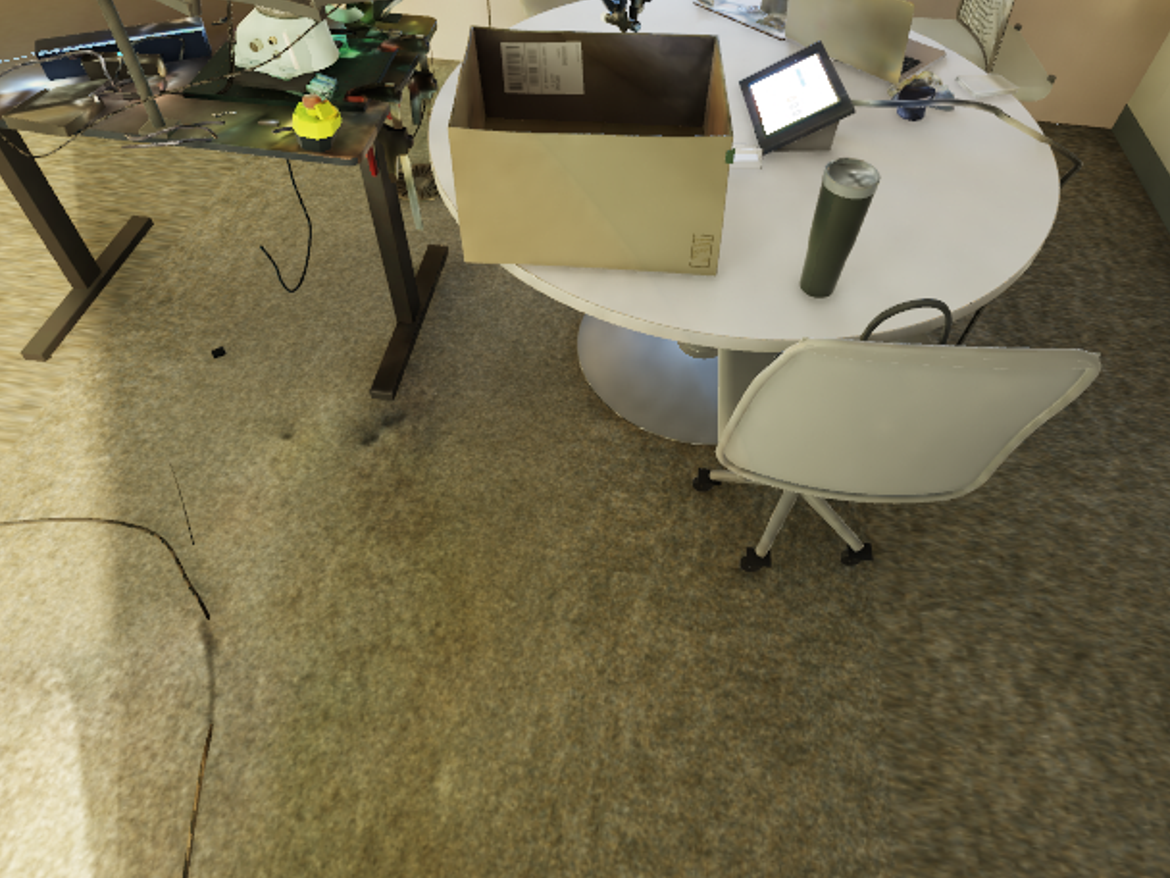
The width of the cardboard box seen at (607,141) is 0.45 m.
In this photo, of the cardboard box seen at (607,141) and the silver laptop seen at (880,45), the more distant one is the silver laptop.
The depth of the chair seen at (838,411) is 1.18 m.
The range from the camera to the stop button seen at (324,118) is 1.49 m.
